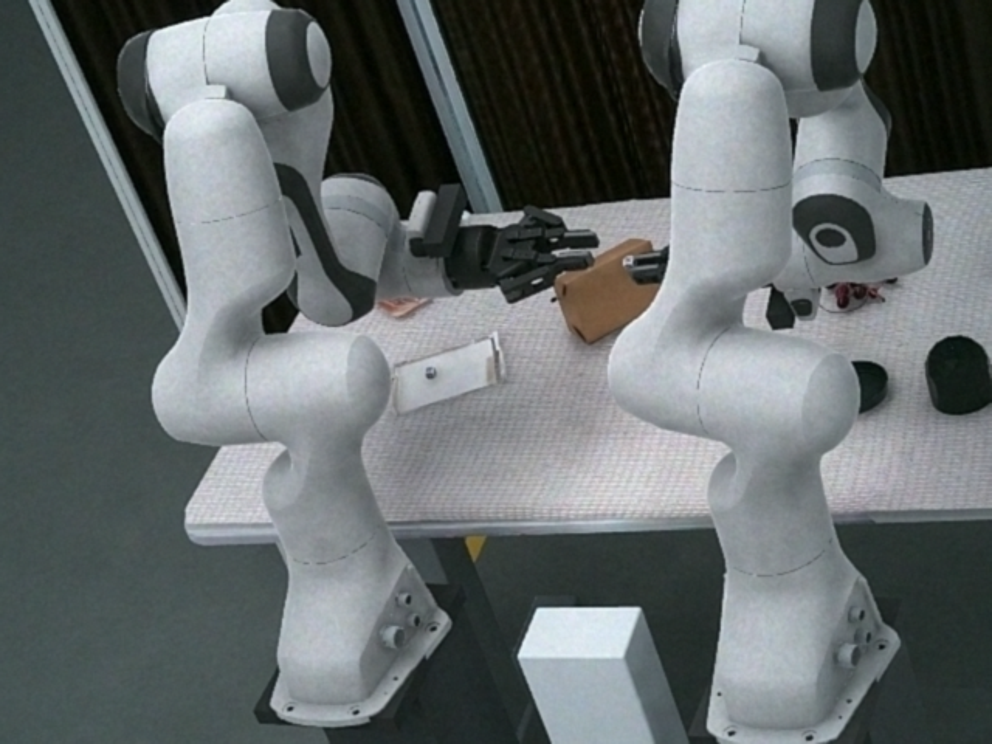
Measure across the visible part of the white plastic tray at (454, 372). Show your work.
Physical span ≈ 14.3 cm
Edge pixels: (392, 390), (503, 355)
Apparent span = √((503 − 392)² + (390 − 355)²) = 116 px
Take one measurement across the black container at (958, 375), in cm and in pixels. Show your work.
Physical span ≈ 8.7 cm
Edge pixels: (954, 336), (963, 415)
Apparent span = √((963 − 954)² + (415 − 336)²) = 80 px
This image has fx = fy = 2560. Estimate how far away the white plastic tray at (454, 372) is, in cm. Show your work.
Depth = focal length × physical span / apparent span = 2560 × 14.3 / 116 = 315.6 cm
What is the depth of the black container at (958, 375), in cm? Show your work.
Depth = focal length × physical span / apparent span = 2560 × 8.7 / 80 = 278.4 cm
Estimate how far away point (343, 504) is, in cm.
264.2
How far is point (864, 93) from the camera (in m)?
2.710
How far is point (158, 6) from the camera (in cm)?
346.6
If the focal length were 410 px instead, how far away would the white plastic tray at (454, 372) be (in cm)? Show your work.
Depth = focal length × physical span / apparent span = 410 × 14.3 / 116 = 50.5 cm
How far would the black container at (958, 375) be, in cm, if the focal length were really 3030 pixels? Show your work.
Depth = focal length × physical span / apparent span = 3030 × 8.7 / 80 = 329.5 cm
